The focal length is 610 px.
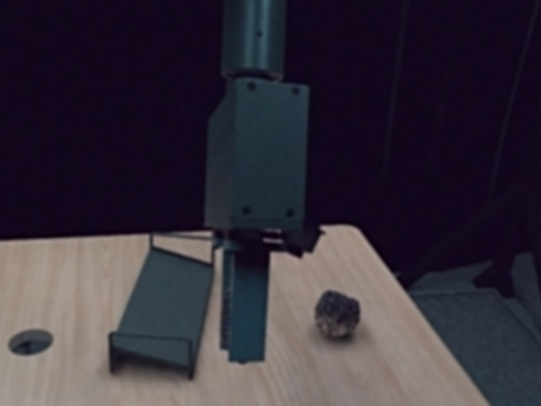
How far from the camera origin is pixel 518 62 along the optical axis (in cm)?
196.2

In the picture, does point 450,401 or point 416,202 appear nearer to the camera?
point 450,401

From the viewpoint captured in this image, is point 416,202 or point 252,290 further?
point 416,202

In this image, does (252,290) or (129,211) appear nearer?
(252,290)

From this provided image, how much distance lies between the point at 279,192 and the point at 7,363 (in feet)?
1.611

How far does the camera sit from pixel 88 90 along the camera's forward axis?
1810 millimetres

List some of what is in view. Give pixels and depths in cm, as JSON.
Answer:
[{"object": "dark grey stand", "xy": [165, 329], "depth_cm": 74.1}, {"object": "dark bristly scourer", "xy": [343, 317], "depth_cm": 76.4}]

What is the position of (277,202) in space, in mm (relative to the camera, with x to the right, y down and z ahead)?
(4, 0, 364)

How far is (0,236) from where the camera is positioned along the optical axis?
1.908m

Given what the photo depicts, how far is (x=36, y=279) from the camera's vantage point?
85.5 centimetres

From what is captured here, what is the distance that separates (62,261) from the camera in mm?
901

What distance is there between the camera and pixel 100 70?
5.825 feet

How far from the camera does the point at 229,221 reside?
0.366 meters

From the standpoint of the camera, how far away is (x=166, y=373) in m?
0.705

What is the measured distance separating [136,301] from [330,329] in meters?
0.247

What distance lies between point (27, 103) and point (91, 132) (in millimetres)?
184

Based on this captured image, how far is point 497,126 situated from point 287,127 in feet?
6.076

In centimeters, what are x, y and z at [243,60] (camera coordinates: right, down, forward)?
(-1.7, -9.5, 42.0)
